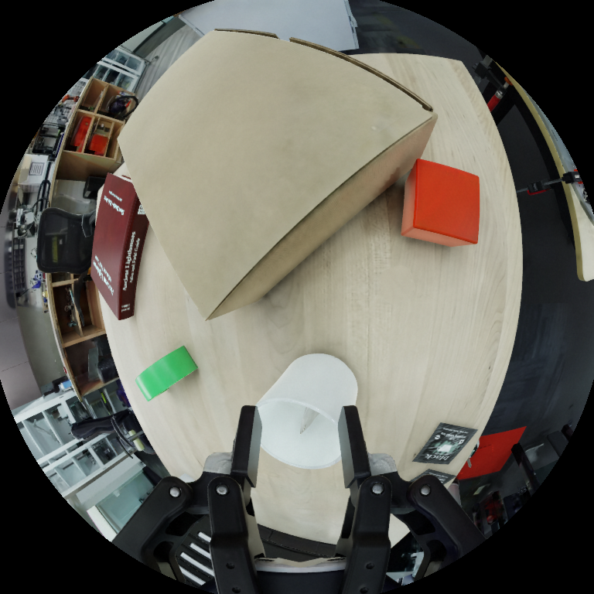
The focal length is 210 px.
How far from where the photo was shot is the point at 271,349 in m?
0.23

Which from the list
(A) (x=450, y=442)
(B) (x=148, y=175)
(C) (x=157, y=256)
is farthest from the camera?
(C) (x=157, y=256)

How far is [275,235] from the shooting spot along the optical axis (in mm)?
116

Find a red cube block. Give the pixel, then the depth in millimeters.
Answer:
(456, 209), 104 millimeters

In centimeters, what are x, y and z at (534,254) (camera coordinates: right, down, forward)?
(133.5, -23.7, 63.3)

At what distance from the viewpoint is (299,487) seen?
27.0 cm

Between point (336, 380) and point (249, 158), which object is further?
point (336, 380)

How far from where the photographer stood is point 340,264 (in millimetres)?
190

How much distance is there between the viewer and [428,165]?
105mm

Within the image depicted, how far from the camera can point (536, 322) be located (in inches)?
26.44

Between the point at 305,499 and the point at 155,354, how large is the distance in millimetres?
397

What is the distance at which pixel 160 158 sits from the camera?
13.8cm

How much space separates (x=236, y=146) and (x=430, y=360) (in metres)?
0.24

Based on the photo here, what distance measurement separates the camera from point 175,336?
0.29 metres

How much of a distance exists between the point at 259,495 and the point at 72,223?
1.86m

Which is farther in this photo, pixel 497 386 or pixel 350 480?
pixel 497 386

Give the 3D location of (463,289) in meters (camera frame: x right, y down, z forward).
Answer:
(0.154, -0.007, 0.154)

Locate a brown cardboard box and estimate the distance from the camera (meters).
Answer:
(203, 156), 0.122 meters

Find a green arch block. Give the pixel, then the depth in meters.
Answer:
[182, 361], 0.266 meters

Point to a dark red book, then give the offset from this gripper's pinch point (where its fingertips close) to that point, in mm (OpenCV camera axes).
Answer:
(110,240), offset (-340, -163, 173)

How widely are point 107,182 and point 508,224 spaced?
24.69 inches
